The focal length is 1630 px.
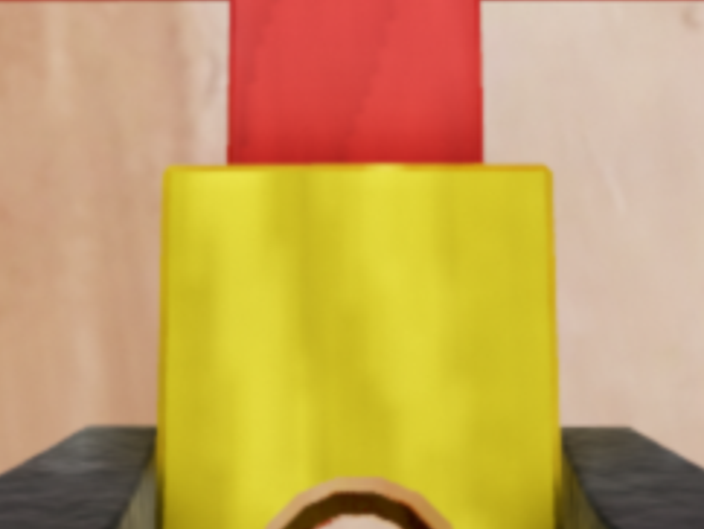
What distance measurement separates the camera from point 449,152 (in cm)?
7.6

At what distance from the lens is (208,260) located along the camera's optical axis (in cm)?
6.5

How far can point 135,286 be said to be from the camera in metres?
0.16

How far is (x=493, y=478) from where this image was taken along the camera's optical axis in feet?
0.21

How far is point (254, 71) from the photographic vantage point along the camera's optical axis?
0.251 ft

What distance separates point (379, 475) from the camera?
64 millimetres

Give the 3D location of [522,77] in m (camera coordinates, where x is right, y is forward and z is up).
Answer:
(0.017, 0.165, 0.019)

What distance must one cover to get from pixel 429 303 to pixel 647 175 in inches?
4.00

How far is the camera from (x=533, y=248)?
2.58 inches

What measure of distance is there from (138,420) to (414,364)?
97mm

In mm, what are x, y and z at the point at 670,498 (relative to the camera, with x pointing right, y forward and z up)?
(12, 60, -9)

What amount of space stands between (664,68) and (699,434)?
37 millimetres

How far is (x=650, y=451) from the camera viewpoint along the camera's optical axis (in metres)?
0.07

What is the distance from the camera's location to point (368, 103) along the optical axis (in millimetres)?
76

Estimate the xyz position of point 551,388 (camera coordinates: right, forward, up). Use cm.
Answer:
(0.8, 6.5, -0.5)
